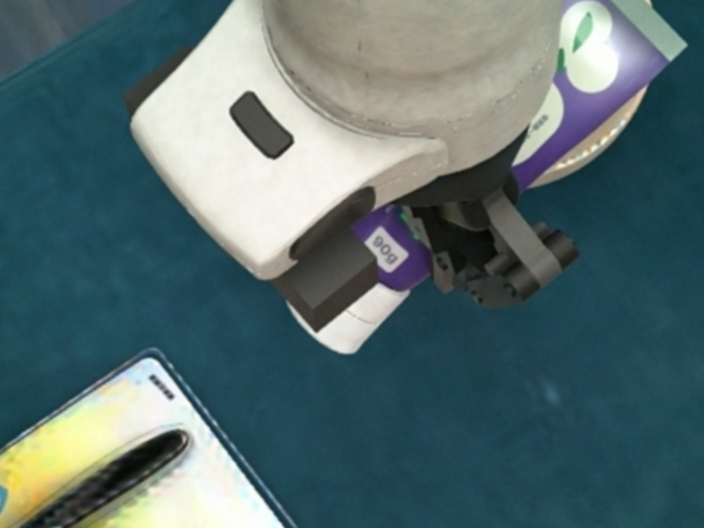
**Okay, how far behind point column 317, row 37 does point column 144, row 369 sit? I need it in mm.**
378 millimeters

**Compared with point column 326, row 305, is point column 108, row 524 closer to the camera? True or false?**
false

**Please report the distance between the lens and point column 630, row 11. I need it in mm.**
1183 millimeters

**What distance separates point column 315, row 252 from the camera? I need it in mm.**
1045 millimeters

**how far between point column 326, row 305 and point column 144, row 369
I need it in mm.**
305 millimeters

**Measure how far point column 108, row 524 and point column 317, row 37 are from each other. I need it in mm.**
398 millimeters

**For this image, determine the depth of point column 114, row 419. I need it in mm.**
1333 millimeters

